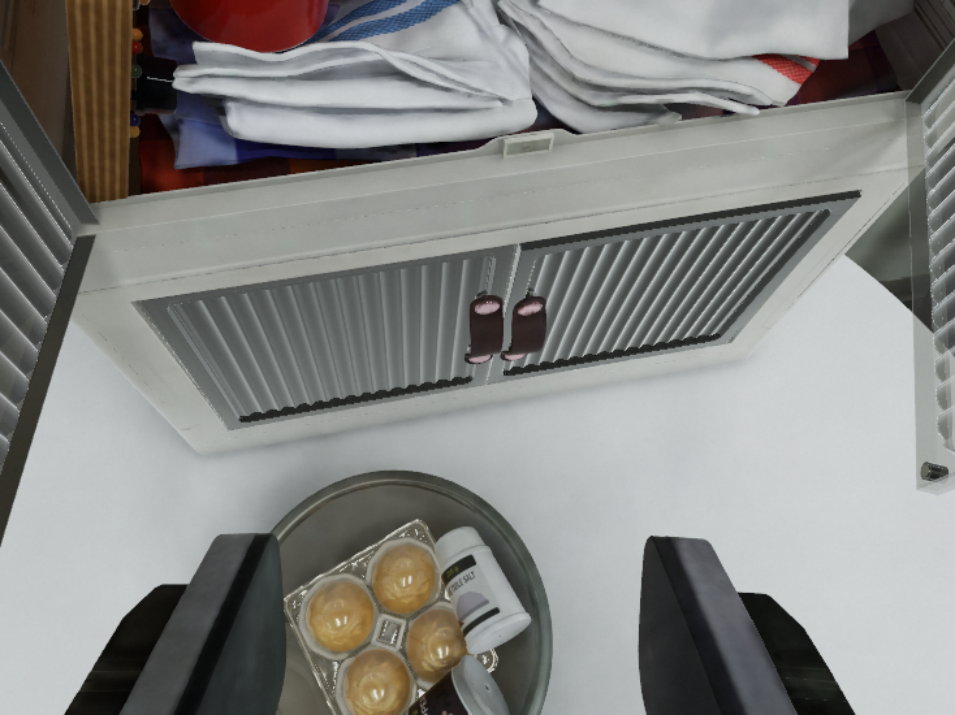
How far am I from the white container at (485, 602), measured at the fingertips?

Around 39.3 cm, I'd say.

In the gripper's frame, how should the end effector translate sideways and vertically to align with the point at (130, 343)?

It's 17.5 cm to the left and 7.8 cm down in the gripper's frame.

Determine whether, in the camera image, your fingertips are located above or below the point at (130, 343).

The fingertips appear below the point at (130, 343) in the camera image.

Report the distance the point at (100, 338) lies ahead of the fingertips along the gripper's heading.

28.9 cm.

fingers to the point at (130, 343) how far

35.6 cm away.

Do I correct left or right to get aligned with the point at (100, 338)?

Confirmed: left.

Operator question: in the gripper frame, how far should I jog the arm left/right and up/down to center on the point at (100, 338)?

To line the gripper up with the point at (100, 338) in its own frame, it should move 18.6 cm to the left and 7.2 cm down.

